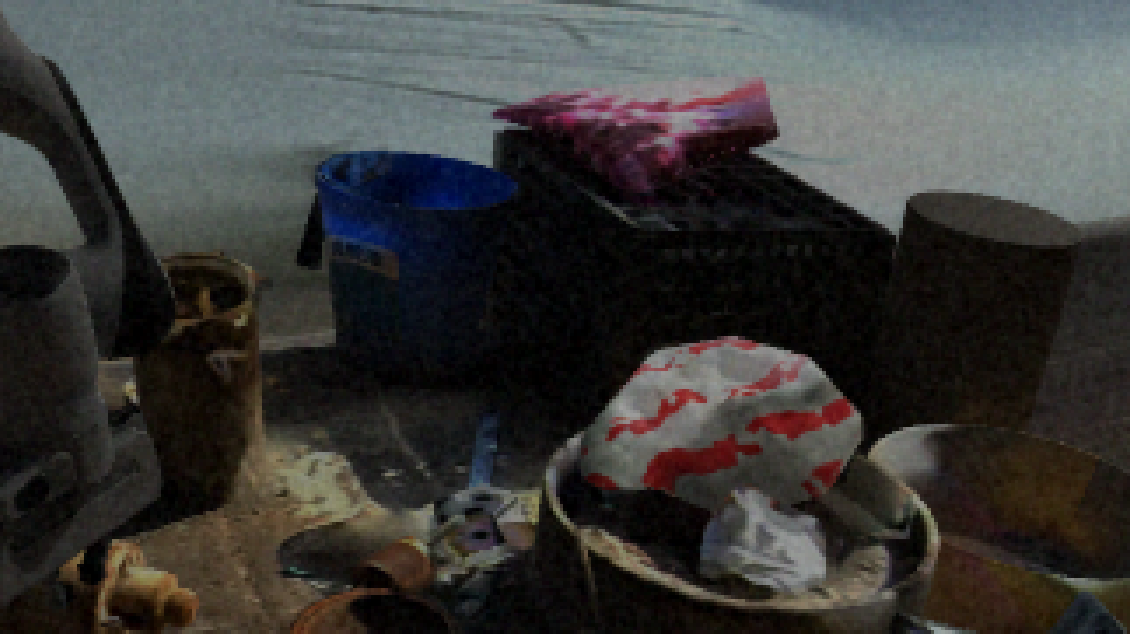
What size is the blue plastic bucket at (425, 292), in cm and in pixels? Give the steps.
Physical size ≈ 28.1 cm
Opposite edges: (301, 238), (492, 278)
Size in the image = √((492 − 301)² + (278 − 238)²) = 195 px
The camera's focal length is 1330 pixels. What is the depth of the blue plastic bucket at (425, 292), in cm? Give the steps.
Distance from the camera = focal length × physical size ÷ size in the image = 1330 × 28.1 ÷ 195 = 191.7 cm
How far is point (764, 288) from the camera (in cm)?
172.2
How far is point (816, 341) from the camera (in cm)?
179.0
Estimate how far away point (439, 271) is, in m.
1.80
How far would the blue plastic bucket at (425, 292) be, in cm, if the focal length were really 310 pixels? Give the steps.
Distance from the camera = focal length × physical size ÷ size in the image = 310 × 28.1 ÷ 195 = 44.7 cm
